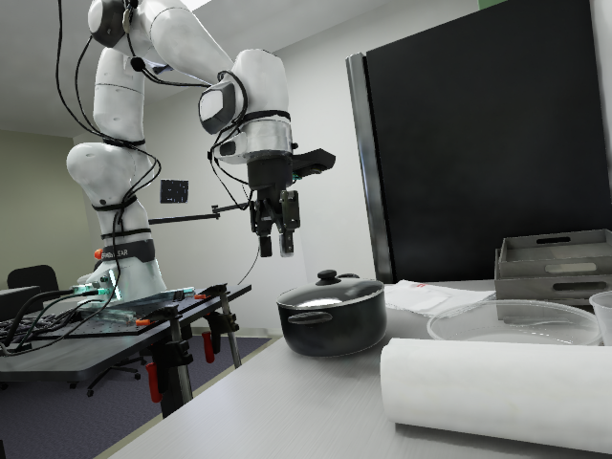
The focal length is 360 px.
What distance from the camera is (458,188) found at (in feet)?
3.988

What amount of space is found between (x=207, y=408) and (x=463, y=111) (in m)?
1.130

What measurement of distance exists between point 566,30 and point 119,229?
134.3 centimetres

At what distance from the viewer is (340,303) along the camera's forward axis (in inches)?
27.50

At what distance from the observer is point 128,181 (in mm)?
886

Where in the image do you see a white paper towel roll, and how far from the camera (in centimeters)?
(549,388), 36.8 centimeters

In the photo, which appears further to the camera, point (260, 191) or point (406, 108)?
point (406, 108)

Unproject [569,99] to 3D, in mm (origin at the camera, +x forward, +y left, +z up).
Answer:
(1049, -767, 377)

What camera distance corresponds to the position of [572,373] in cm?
36.4

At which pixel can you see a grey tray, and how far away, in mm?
(547, 292), 734 mm

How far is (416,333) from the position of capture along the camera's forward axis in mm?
779

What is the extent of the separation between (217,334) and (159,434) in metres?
0.433

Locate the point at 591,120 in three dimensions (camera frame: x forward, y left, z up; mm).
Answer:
(1031, -817, 313)

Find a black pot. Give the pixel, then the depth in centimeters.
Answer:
(313, 325), 68.7 centimeters

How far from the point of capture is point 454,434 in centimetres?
43.3

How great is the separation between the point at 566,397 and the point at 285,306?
49.1 cm

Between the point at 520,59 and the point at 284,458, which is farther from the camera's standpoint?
the point at 520,59

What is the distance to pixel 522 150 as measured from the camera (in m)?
1.117

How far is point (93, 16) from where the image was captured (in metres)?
0.757

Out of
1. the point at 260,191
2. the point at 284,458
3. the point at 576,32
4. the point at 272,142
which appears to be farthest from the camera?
the point at 576,32

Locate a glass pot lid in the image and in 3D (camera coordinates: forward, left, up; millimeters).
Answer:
[318,293], at (753, -27, -133)
